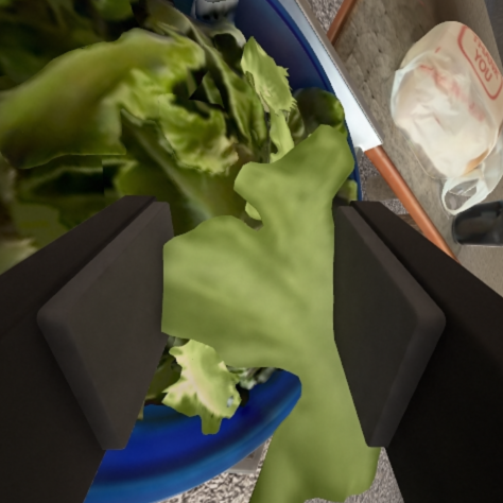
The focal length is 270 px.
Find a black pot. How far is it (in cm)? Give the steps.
Location: (492, 221)
Edges: (488, 201), (488, 245)
Span in pixels = 245 − 201 = 44 px
Actual span ≈ 12.9 cm
Depth = focal length × actual span ÷ span in pixels = 270 × 12.9 ÷ 44 = 79.2 cm
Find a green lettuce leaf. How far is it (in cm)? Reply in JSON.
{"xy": [250, 274], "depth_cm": 6.1}
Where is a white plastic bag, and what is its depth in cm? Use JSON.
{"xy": [480, 123], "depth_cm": 59.7}
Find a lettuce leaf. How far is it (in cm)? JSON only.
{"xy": [282, 96], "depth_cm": 19.1}
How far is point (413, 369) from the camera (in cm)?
3.3
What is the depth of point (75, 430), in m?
0.03
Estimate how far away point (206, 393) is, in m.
0.17
